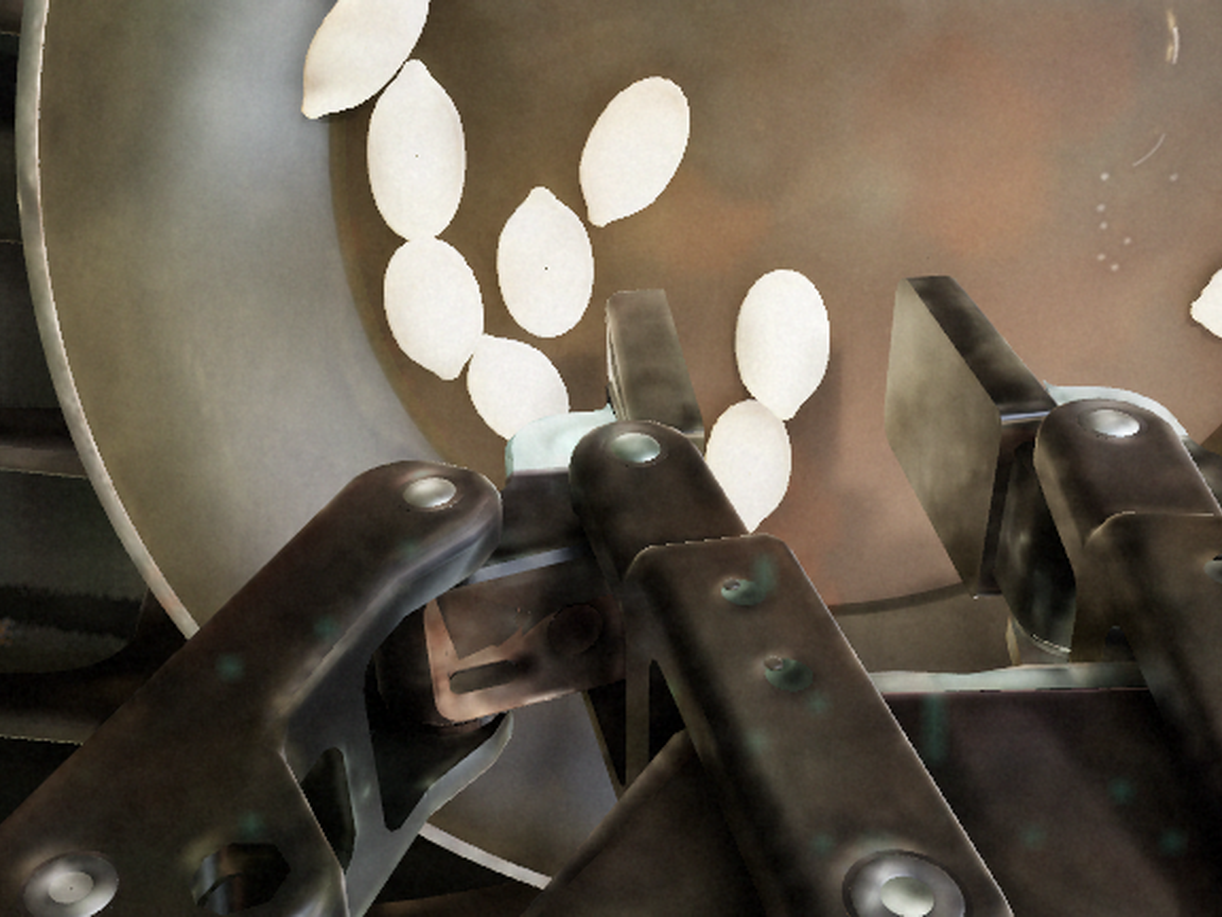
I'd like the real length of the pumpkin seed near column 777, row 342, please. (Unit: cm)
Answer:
Lengthwise, the pumpkin seed near column 777, row 342 comes in at around 2.2 centimeters.
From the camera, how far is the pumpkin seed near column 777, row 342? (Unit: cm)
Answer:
The pumpkin seed near column 777, row 342 sits 19.4 centimeters from the camera.
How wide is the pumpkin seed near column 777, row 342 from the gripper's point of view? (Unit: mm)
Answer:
The pumpkin seed near column 777, row 342 is roughly 13 millimeters across.
